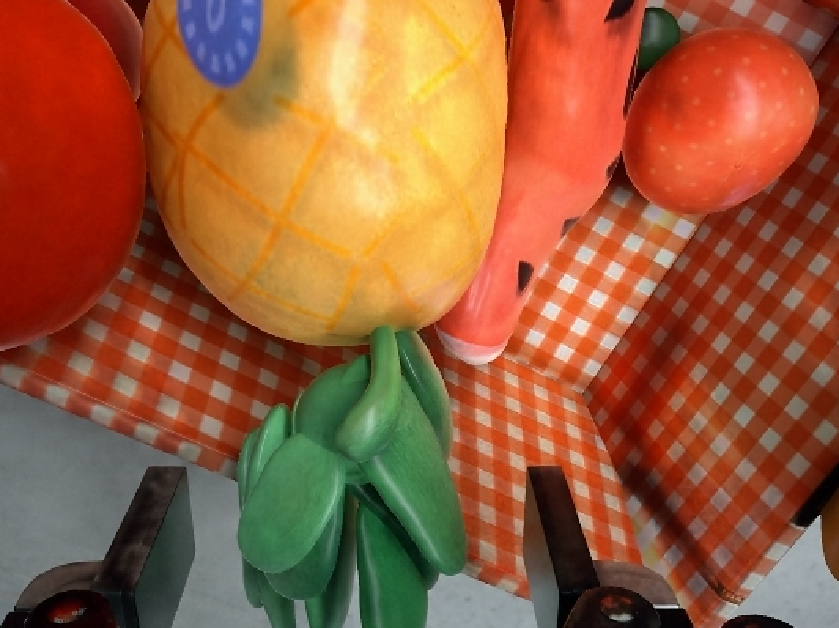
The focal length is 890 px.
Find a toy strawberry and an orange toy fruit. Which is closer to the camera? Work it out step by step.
Toy strawberry: pixel (702, 103), depth ~ 21.5 cm
Orange toy fruit: pixel (318, 142), depth ~ 15.4 cm
Compare the depths: 15.4 < 21.5
Closer: orange toy fruit
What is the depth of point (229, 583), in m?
0.343
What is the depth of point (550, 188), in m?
0.220
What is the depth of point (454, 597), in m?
0.348
